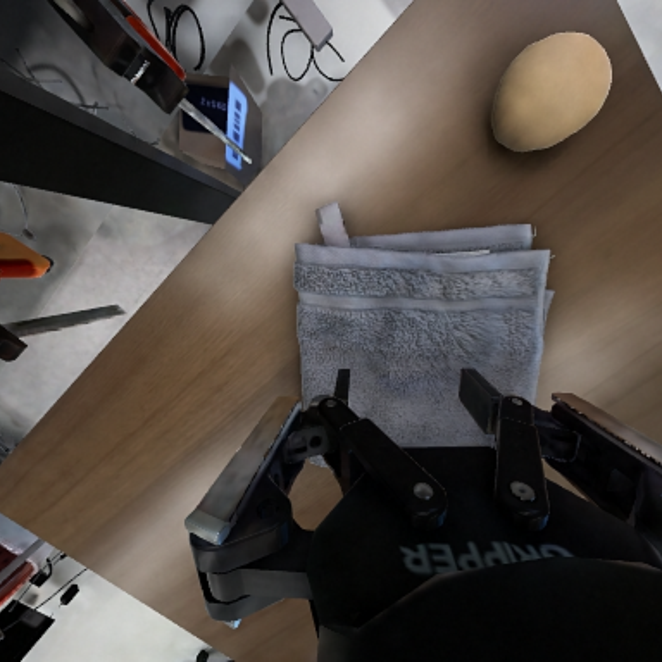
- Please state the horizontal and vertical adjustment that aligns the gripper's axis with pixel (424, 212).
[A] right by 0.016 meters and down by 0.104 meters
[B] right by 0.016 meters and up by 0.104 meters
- [B]
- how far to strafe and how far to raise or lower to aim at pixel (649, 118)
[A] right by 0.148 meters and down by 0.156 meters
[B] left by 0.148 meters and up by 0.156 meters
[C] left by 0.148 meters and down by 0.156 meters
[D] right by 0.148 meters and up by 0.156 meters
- [D]
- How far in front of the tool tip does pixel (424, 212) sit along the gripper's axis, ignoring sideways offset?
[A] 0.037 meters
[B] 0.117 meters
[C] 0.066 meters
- [A]
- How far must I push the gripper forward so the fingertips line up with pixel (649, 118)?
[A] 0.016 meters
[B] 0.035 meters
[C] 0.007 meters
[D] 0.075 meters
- [B]
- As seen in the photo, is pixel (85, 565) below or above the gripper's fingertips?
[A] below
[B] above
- [A]
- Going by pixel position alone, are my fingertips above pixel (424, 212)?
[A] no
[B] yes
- [A]
